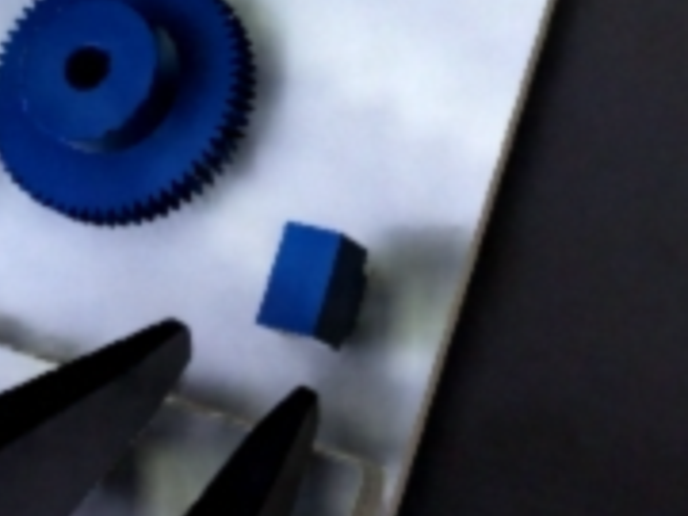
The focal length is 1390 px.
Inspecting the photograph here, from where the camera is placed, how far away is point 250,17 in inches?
12.50

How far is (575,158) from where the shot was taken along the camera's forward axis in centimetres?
29.1

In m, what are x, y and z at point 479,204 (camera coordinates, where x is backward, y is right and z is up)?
(-0.289, 0.028, 0.011)

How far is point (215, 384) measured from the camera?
301 millimetres

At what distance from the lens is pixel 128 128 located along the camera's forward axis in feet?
0.99

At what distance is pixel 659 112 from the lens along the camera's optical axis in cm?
28.7

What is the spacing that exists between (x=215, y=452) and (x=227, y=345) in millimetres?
28

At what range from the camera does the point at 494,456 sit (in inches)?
11.16

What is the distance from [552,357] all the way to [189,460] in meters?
0.08

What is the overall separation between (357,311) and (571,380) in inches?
1.84

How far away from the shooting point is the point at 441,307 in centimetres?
28.7

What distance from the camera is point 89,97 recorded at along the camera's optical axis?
0.994ft

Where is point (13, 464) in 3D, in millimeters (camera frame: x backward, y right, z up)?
(-244, -56, -35)

